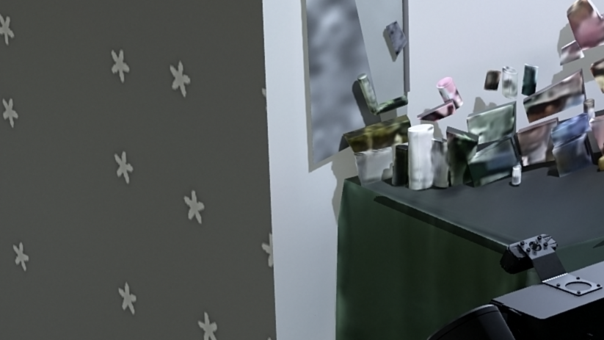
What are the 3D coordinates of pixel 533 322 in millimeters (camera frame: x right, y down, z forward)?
(337, 222, 2835)

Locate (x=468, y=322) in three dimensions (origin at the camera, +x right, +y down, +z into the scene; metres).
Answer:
(0.239, 0.218, 2.799)

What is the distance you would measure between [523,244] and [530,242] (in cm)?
2.0

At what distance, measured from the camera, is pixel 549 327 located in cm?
283.4

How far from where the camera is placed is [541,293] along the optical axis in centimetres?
291.9

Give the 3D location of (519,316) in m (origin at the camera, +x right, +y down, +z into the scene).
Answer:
(0.318, 0.215, 2.853)

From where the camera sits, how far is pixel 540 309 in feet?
9.37

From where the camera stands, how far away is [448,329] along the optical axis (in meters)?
2.80

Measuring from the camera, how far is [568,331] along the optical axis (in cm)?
286.2

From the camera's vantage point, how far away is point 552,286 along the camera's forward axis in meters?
2.94

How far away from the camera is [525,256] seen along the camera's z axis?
2973 millimetres

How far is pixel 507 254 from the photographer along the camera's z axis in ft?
9.77

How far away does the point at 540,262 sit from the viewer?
297.2 centimetres
